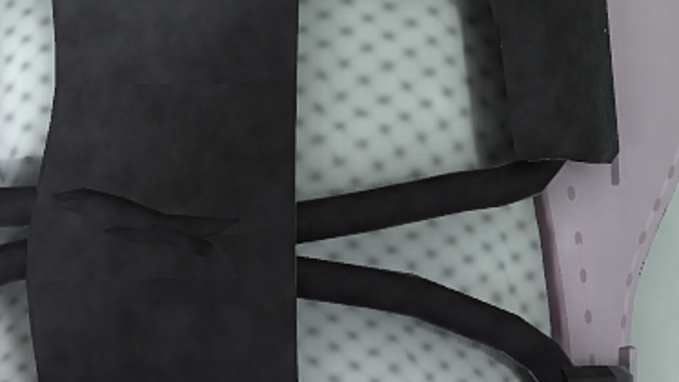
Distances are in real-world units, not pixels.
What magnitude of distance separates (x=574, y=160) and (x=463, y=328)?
0.041 feet

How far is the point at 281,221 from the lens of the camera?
9.4 cm

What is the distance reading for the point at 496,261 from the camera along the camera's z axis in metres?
0.104

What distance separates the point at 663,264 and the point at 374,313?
0.97 inches

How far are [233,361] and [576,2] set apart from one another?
31mm

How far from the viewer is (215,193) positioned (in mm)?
95

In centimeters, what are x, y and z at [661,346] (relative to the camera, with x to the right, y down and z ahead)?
(2.2, 1.1, 11.5)

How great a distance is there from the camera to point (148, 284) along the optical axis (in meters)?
0.093

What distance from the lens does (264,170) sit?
95mm

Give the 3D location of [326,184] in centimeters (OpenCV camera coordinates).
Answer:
(-0.1, 0.0, 10.1)

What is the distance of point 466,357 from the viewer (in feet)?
0.335

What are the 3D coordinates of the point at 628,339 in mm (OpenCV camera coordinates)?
(19, 10, 110)

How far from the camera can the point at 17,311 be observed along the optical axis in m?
0.100

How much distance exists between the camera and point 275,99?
0.319 feet

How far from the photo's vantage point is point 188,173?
0.314ft
